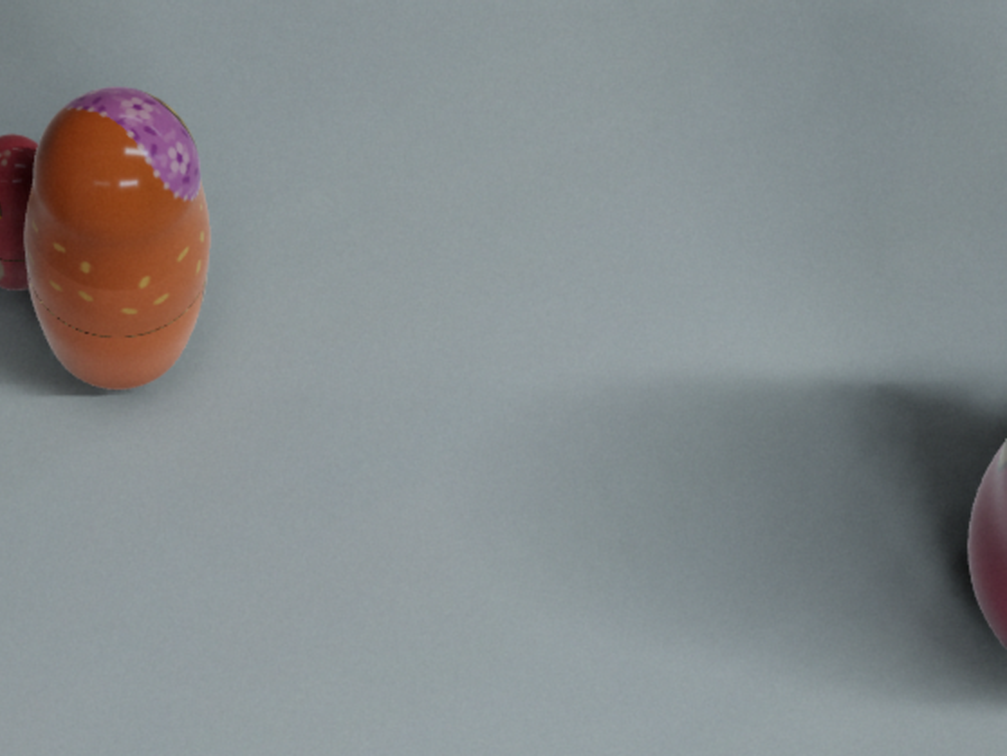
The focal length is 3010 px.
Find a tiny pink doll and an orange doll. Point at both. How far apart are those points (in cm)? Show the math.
Tiny pink doll: pixel (15, 273), depth ~ 71.3 cm
Orange doll: pixel (94, 269), depth ~ 65.7 cm
Offset across the image ~ 2.3 cm
Depth offset = 71.3 - 65.7 = 5.6 cm
Straight-line distance = sqrt(offset across the image**2 + depth offset**2) = sqrt(2.3**2 + 5.6**2) = 6.1 cm
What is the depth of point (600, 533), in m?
0.70
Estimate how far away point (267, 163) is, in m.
0.75
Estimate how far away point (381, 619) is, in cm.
69.0
